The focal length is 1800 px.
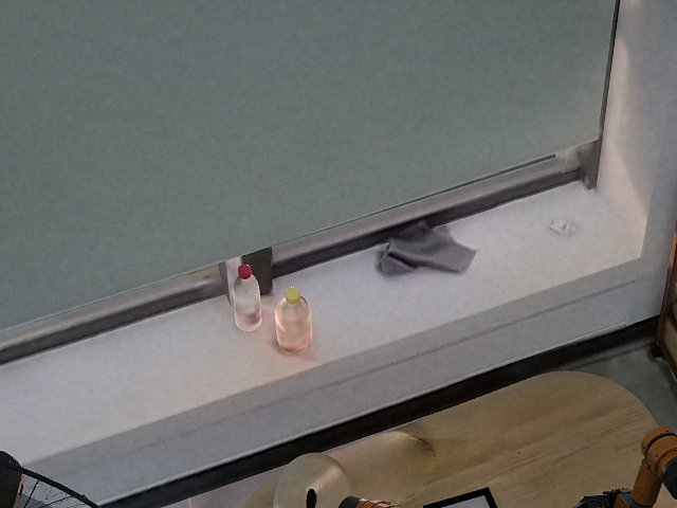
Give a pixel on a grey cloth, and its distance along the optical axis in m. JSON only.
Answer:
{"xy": [430, 248], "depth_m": 4.518}

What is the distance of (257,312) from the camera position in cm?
433.2

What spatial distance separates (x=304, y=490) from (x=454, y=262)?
85.1 cm

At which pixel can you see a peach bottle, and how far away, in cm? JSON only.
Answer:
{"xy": [290, 324], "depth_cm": 423.3}

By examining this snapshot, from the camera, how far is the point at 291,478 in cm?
392.4

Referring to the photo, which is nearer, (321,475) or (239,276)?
(321,475)

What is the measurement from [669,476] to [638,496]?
0.521ft

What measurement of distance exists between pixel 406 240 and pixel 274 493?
891 millimetres

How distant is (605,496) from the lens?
366.7 centimetres

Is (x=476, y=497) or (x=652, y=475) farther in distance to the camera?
(x=476, y=497)

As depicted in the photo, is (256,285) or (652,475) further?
(256,285)

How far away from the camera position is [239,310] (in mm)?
4313

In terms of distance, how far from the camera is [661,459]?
11.334 feet

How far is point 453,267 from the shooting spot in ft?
14.747

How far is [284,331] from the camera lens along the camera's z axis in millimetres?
4262

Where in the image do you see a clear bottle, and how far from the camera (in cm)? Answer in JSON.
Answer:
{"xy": [242, 305], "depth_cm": 428.9}

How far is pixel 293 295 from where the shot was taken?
4.200m

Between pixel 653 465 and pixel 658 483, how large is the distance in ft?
0.292

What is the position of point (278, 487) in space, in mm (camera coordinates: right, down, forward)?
(-130, 508, 3907)

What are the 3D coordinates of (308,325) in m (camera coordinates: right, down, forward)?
(-0.072, 0.170, 4.263)
